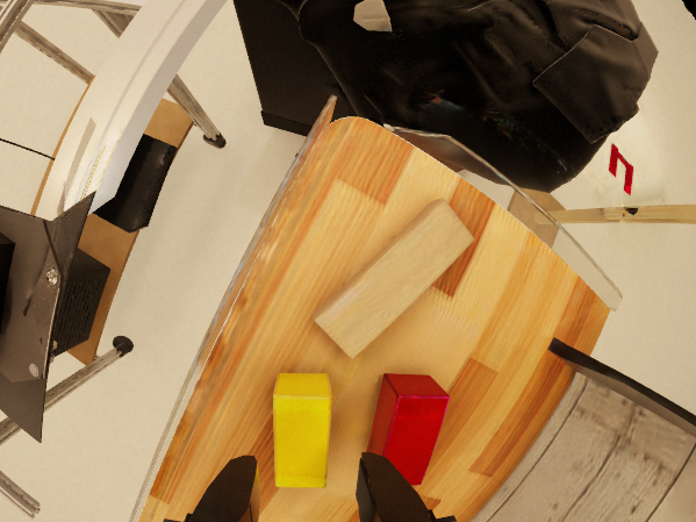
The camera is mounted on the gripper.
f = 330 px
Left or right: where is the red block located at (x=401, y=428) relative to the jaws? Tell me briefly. The answer is right.
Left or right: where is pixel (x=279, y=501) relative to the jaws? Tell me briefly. The answer is left.
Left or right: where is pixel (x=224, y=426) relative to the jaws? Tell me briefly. The answer is left.
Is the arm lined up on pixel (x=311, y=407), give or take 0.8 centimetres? No.
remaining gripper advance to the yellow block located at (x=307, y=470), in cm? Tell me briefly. About 2.7 centimetres, forward only.
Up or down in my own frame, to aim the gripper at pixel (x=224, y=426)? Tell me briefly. It's down in the gripper's frame.
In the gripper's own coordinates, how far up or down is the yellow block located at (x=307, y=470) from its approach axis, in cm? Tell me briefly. You'd move 2.0 centimetres down.
